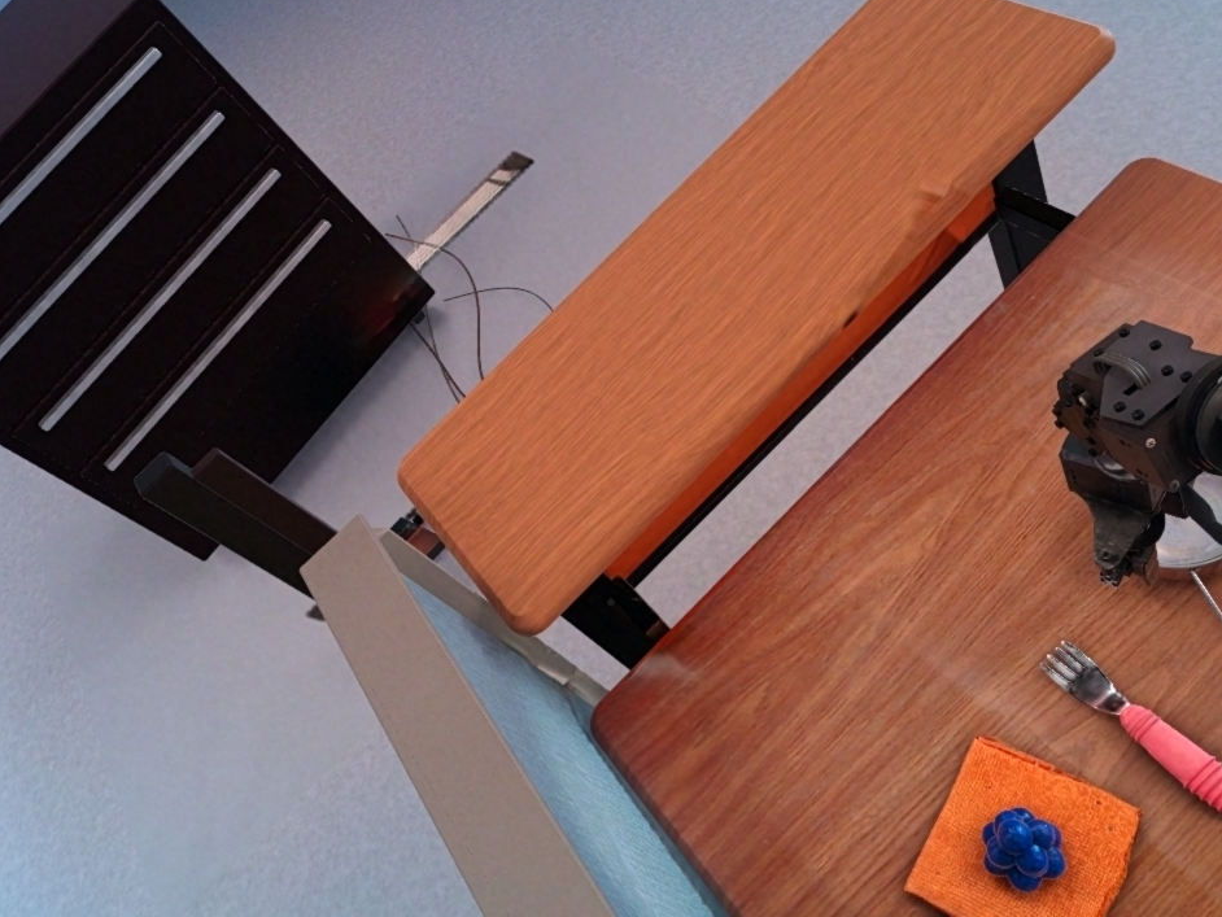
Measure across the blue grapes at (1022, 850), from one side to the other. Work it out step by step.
Actual size ≈ 4.0 cm
Edges: (1007, 877), (1042, 819)
Apparent size = √((1042 − 1007)² + (877 − 819)²) = 68 px
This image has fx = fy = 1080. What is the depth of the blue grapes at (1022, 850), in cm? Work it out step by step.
Depth = focal length × actual size / apparent size = 1080 × 4.0 / 68 = 63.5 cm
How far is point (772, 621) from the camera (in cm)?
79.8
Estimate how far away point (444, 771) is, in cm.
58.9
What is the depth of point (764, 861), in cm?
71.1
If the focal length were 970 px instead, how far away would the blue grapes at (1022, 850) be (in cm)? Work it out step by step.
Depth = focal length × actual size / apparent size = 970 × 4.0 / 68 = 57.1 cm
